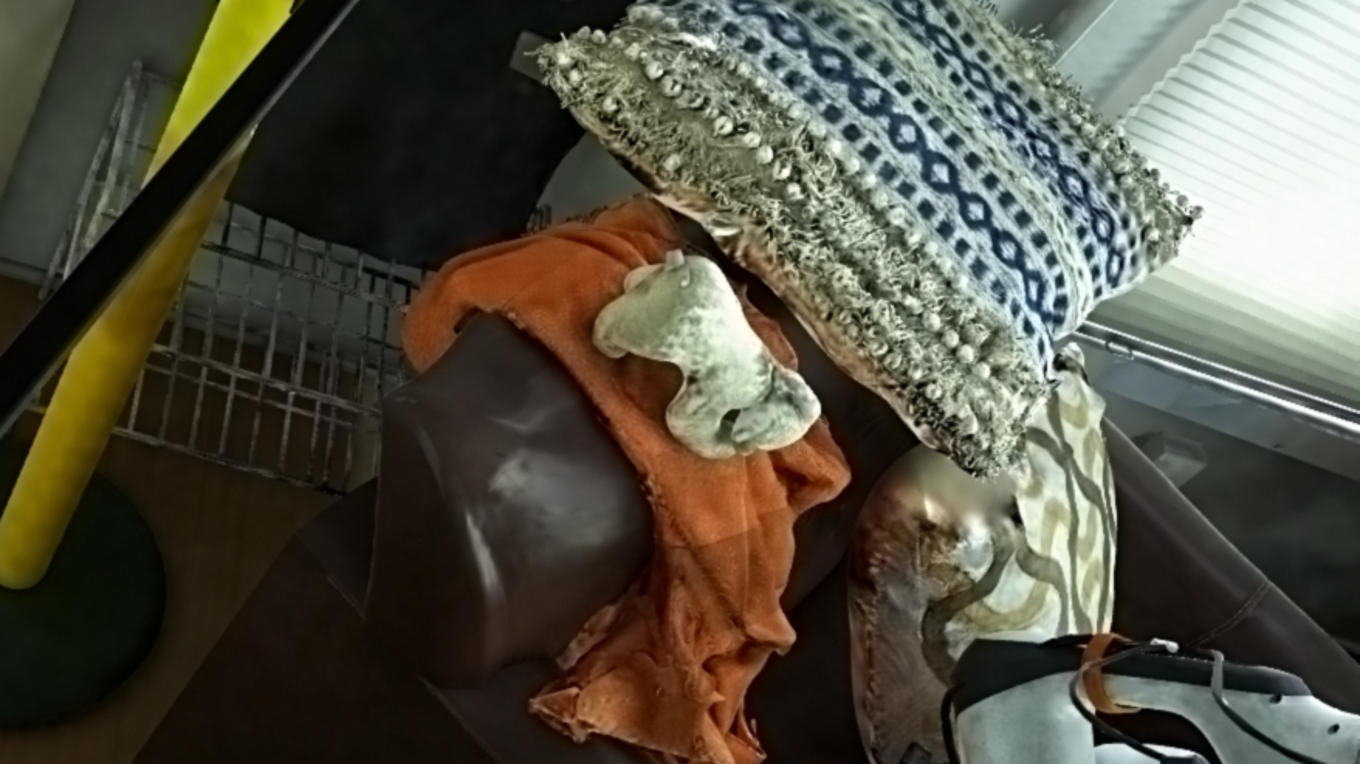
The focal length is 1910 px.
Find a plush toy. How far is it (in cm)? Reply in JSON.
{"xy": [696, 338], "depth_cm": 137.1}
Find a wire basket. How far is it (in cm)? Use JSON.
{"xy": [206, 245], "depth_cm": 191.7}
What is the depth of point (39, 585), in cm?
202.8
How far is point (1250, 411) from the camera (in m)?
2.538
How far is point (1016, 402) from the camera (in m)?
1.501
